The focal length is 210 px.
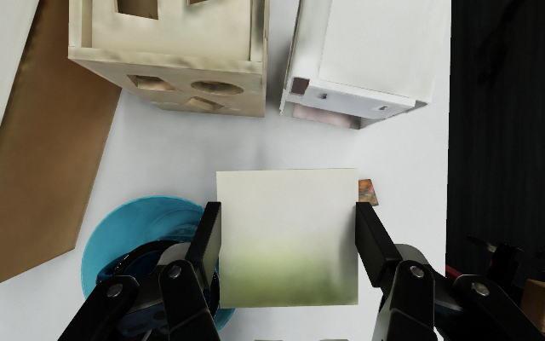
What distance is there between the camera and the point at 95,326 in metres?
0.06

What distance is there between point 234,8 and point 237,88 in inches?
2.46

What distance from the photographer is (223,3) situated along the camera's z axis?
166mm

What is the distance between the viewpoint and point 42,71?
7.58 inches

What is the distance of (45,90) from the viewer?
20.0 cm

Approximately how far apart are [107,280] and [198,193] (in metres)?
0.23

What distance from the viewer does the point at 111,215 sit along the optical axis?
233 mm

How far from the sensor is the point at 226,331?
12.06 inches

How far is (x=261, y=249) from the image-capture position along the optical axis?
0.12 meters

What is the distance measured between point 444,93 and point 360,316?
34.2cm

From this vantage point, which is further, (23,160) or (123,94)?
(123,94)

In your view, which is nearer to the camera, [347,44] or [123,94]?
[347,44]

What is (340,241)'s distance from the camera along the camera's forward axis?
11.8 cm

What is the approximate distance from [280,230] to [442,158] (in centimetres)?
30.9

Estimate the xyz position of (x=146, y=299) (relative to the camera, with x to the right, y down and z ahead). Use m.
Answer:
(-0.044, 0.046, 0.076)

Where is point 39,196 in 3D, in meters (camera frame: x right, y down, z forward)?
(-0.245, 0.027, 0.226)

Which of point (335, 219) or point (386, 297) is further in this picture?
point (335, 219)
